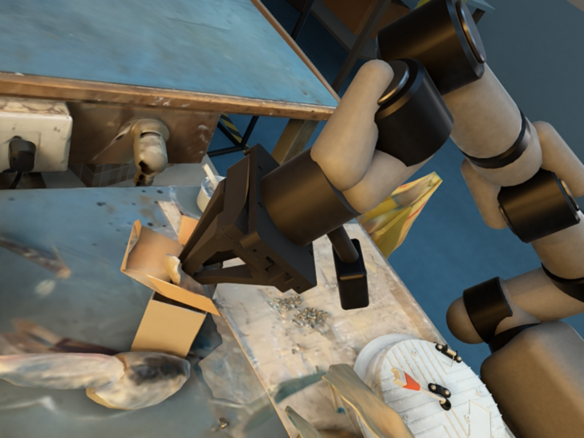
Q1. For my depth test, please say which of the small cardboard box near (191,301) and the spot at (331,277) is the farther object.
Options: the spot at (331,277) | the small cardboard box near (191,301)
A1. the spot at (331,277)

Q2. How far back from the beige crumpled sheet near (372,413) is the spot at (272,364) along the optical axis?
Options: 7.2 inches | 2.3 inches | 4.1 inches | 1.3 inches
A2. 2.3 inches

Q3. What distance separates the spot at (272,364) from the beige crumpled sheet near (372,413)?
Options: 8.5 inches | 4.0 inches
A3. 4.0 inches

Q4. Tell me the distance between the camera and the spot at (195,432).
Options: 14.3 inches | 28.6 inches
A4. 14.3 inches

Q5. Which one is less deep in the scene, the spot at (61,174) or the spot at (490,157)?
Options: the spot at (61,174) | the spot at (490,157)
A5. the spot at (490,157)

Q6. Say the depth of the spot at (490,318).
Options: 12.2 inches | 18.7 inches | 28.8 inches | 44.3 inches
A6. 28.8 inches

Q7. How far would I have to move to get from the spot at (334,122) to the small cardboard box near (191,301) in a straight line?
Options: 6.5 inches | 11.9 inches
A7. 6.5 inches

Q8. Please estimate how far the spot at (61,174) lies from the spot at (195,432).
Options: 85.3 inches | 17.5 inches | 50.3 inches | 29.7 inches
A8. 29.7 inches

